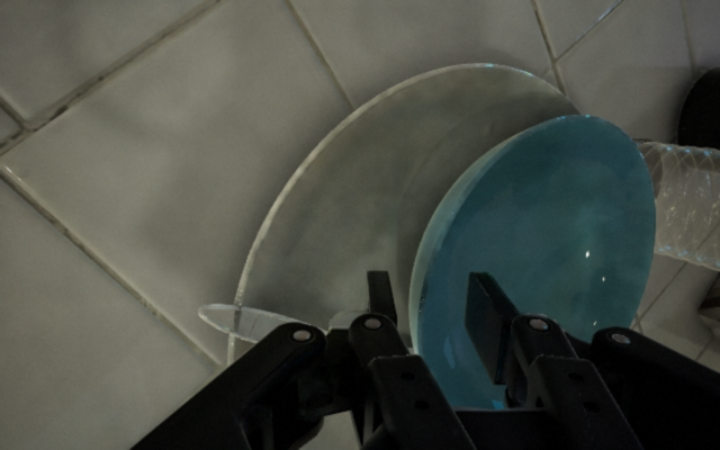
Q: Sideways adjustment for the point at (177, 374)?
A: Left 96 millimeters.
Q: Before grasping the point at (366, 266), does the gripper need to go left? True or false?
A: True.
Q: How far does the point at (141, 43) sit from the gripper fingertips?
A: 129 millimeters.
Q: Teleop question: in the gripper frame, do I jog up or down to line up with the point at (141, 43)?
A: Up.
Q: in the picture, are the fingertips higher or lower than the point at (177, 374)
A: Higher.
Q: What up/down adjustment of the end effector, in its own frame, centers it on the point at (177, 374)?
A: Down 38 millimeters.
